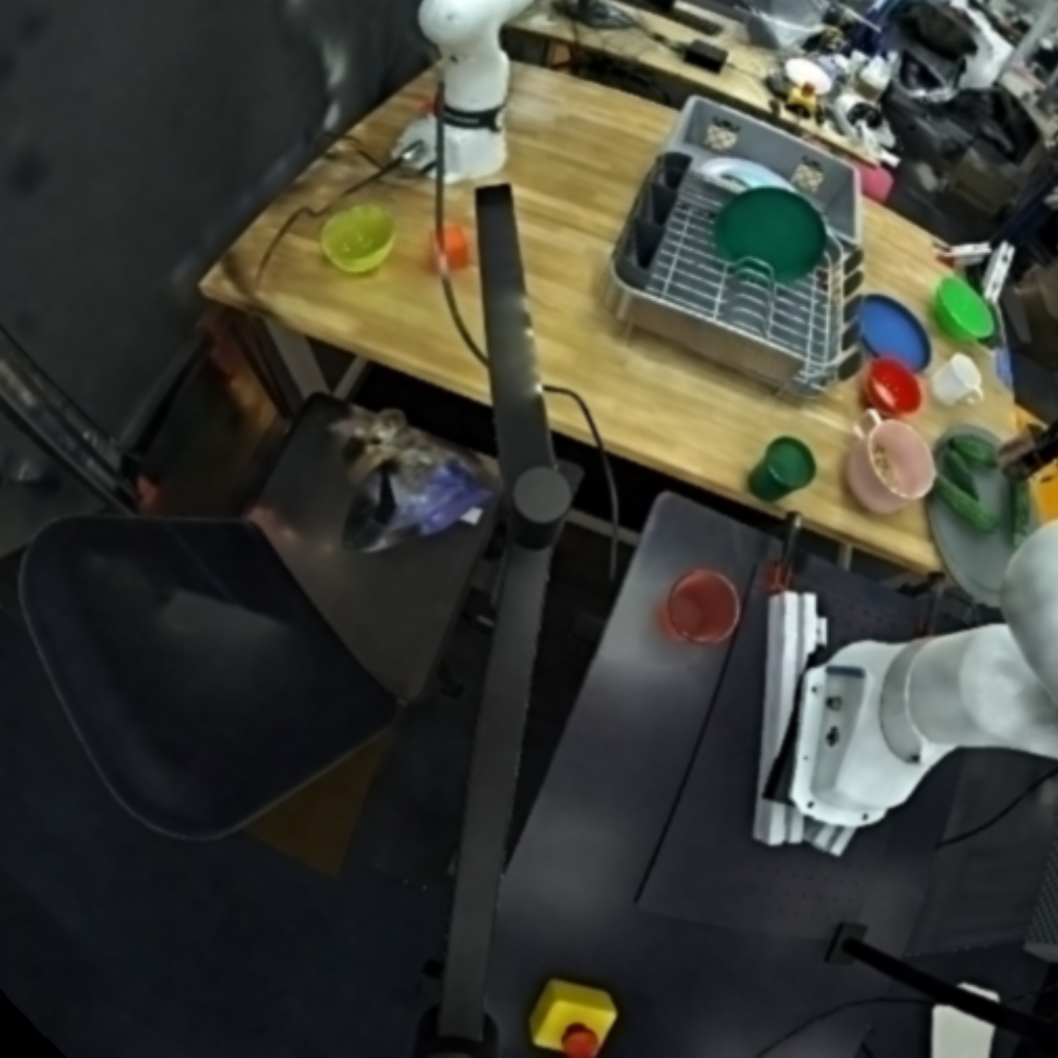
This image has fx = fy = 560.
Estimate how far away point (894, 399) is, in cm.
90.3
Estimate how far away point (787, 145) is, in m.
1.021
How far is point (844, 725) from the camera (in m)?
0.496
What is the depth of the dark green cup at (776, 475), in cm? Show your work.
True size ≈ 10.0 cm
Edge pixels: (755, 497), (806, 446)
Apparent size = √((806 − 755)² + (497 − 446)²) = 72 px
Distance from the camera = focal length × true size / apparent size = 560 × 10.0 / 72 = 77.8 cm
